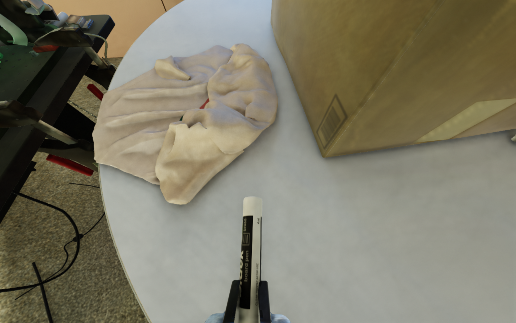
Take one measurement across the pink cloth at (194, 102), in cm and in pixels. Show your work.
Physical span: about 34.1 cm
Edge pixels: (122, 170), (253, 49)
Span in the image = sqrt((253 - 122)^2 + (170 - 49)^2) = 178 px
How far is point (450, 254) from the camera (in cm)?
19.8
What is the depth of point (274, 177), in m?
0.246
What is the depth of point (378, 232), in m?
0.210
